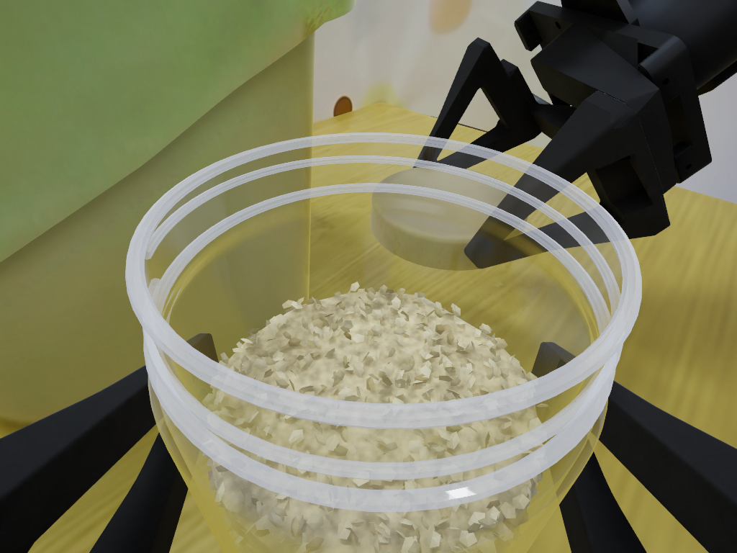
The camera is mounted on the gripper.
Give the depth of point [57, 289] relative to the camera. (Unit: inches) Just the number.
6.8
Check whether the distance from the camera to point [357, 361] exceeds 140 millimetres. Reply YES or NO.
NO.
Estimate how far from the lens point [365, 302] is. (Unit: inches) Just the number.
4.9
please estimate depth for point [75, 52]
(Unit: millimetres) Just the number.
120
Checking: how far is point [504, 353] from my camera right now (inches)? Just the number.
4.3
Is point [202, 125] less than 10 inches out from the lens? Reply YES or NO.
YES.
